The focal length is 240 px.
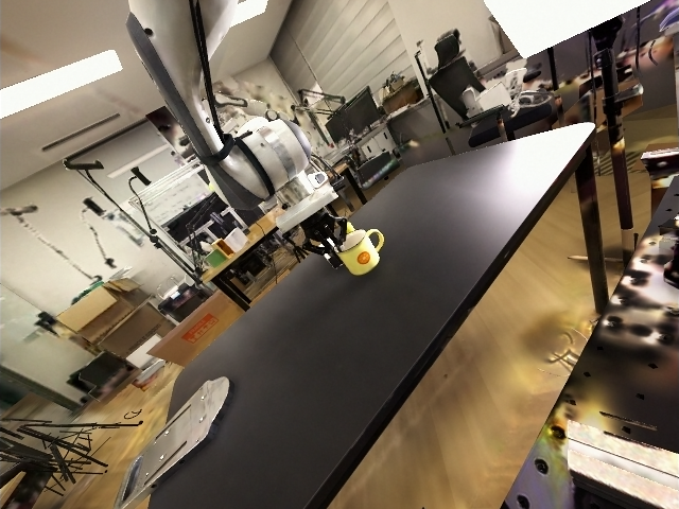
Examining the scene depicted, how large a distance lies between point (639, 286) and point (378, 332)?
1.116ft

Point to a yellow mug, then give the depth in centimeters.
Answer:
(360, 252), 56.6 centimeters

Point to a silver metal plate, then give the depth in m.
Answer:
(156, 464), 0.495 m

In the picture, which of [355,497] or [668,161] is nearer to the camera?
[668,161]

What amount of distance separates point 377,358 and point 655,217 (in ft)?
1.33

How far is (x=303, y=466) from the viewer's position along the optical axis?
346 millimetres

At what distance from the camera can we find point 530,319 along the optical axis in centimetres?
102.9

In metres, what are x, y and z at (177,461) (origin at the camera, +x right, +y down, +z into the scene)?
(-0.322, 0.413, 0.470)

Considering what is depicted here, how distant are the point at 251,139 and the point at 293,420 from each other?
48.4 centimetres

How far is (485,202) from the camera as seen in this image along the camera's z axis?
1.952 feet

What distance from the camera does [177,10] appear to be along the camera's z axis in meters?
0.23

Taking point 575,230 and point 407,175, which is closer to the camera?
point 407,175

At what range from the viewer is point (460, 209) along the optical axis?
2.067 feet

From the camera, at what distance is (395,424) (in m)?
1.01

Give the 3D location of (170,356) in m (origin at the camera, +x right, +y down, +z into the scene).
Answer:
(-1.092, 0.661, 1.524)

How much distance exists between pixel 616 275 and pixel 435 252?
102.1cm

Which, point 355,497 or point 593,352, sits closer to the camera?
point 593,352

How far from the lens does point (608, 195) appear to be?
1.29m

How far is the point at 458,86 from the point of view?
1648 millimetres
